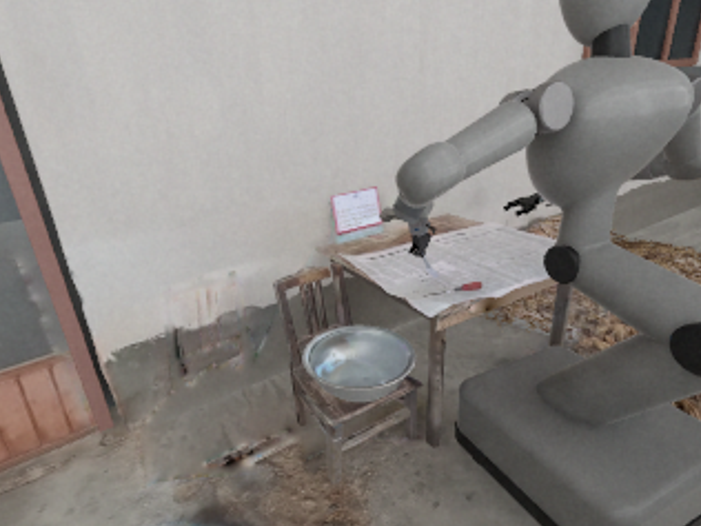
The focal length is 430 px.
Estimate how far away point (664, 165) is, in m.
1.255
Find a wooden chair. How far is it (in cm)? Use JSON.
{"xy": [324, 405], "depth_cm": 132.4}
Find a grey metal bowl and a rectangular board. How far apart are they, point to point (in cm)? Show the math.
Grey metal bowl: pixel (342, 362), depth ≈ 152.2 cm
Rectangular board: pixel (353, 207), depth ≈ 184.7 cm
Difference in the image plane ≈ 60.7 cm
Depth difference = 184.7 - 152.2 = 32.5 cm
Distance = √(difference in the image plane² + depth difference²) = √(60.7² + 32.5²) = 68.9 cm
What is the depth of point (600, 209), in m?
1.027
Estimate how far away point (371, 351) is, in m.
1.540
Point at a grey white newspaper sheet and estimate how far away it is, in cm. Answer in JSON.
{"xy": [502, 245], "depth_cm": 167.7}
